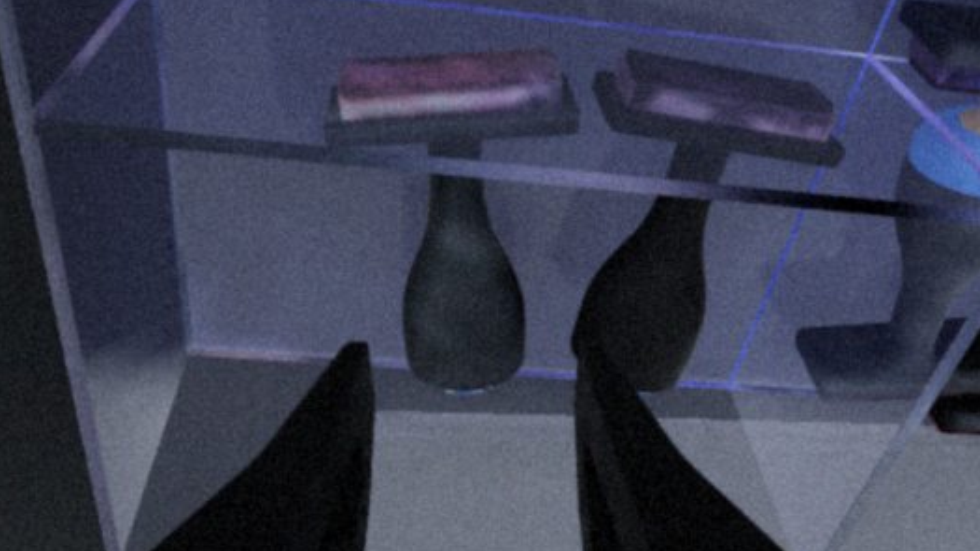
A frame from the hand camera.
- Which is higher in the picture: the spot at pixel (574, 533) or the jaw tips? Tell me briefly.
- The jaw tips are higher in the picture.
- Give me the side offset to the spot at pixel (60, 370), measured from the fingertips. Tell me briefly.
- Close to 8.8 cm left.
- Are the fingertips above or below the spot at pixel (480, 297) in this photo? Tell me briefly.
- The fingertips appear below the spot at pixel (480, 297) in the photo.
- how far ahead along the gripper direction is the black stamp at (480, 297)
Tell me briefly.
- Estimated 1.9 cm.
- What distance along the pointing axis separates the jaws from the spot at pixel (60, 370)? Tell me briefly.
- 3.4 cm ahead.
